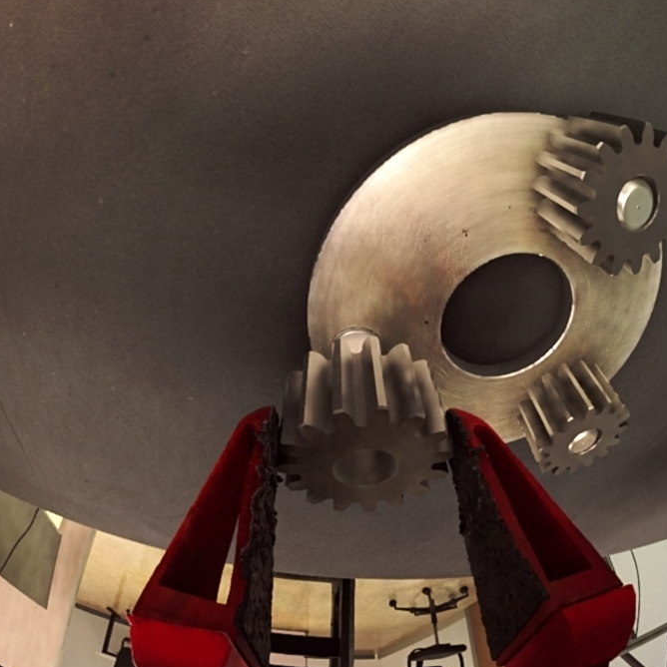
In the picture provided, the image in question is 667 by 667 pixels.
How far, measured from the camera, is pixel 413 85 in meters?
0.090

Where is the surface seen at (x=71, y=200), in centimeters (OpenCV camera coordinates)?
(-8.9, -4.4, 10.7)

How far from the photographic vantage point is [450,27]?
0.079 metres

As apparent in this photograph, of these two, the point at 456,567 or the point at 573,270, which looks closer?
the point at 573,270

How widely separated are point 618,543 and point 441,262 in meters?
0.403

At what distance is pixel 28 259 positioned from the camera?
11.8 centimetres

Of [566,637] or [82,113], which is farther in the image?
[82,113]

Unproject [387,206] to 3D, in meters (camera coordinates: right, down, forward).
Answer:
(0.015, -0.035, 0.102)

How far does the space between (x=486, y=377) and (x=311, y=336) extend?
6.8 cm

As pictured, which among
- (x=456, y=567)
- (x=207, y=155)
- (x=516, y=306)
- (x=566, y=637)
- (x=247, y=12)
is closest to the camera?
(x=566, y=637)

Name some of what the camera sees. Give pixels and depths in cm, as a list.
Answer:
- metal gear [375, 444]: 8.2 cm

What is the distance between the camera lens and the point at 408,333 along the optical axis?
0.415 feet

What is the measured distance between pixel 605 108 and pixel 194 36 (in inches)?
4.95

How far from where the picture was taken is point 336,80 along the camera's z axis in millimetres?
90

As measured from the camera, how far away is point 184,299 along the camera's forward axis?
0.129 m

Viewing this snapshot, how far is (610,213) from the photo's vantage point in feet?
0.248

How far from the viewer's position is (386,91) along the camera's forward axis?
91 mm

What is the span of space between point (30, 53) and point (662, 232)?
199mm
